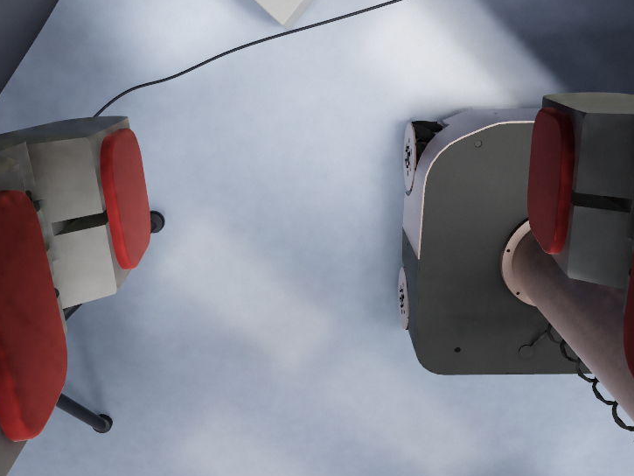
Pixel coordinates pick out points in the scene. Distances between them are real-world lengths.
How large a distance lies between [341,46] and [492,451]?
109.4cm

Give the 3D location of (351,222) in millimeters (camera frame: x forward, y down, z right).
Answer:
(1229, -35, 78)

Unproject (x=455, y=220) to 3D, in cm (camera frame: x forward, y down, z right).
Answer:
(97.1, -3.1, 24.8)

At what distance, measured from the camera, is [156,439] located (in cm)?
143.0

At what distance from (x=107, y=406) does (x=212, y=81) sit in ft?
2.853

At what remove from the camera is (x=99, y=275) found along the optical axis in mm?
115

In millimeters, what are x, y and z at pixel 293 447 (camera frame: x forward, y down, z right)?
(1437, 556, -63)

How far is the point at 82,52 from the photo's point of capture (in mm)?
1108

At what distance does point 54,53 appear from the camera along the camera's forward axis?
111.0 cm

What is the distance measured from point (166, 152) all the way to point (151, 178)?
2.69 inches

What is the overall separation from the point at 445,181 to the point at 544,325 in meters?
0.353

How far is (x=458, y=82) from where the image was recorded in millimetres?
1127

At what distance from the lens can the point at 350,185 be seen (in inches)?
47.27

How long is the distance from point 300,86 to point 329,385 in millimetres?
735

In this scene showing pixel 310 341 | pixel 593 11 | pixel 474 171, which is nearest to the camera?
pixel 474 171

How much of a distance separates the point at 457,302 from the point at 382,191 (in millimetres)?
313

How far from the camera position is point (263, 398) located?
1.386 meters

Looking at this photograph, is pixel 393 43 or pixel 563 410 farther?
pixel 563 410

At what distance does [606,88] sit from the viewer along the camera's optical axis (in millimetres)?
1131

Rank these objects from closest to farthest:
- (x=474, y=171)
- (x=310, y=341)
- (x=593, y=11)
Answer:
(x=474, y=171)
(x=593, y=11)
(x=310, y=341)

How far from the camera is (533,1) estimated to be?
107.5 cm

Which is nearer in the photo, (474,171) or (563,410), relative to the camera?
(474,171)

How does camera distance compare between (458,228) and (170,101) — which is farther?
(170,101)
